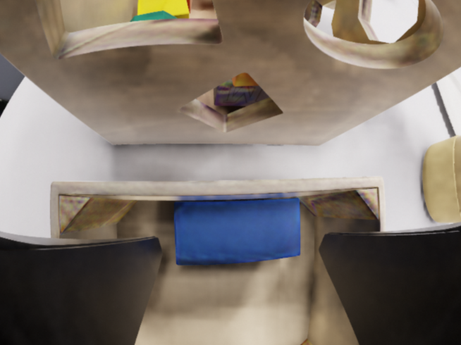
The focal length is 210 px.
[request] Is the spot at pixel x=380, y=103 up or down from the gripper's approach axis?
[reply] Up.
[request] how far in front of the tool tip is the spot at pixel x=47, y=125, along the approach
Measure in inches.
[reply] Approximately 2.2in.
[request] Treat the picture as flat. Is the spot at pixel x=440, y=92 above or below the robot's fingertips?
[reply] Above.
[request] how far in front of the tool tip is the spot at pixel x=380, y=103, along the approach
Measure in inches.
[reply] Approximately 0.4in.
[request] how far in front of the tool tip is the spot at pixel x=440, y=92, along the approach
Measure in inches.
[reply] Approximately 5.4in.
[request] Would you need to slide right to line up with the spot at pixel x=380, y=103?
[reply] Yes.
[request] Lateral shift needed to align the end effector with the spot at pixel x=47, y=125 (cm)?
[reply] 14.4cm left.
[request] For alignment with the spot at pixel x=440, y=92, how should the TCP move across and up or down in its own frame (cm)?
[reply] 30.8cm right; 9.0cm up.
